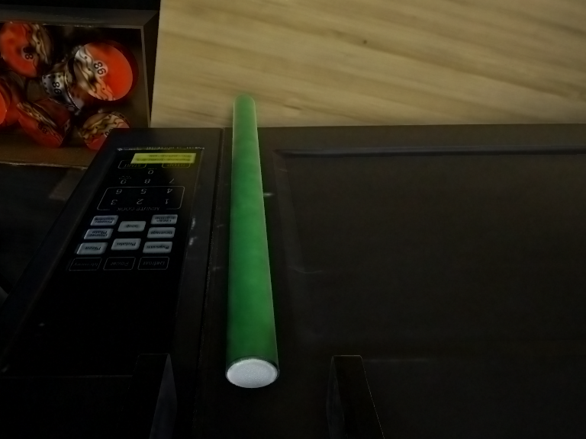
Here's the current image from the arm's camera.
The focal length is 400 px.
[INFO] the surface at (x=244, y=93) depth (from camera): 300 millimetres.
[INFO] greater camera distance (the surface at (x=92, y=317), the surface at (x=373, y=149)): The surface at (x=373, y=149).
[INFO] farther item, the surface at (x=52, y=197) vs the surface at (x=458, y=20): The surface at (x=52, y=197).
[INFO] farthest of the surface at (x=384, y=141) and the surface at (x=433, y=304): The surface at (x=384, y=141).
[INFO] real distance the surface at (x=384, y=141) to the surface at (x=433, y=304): 151 millimetres.
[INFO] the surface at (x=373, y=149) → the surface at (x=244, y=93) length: 104 millimetres.
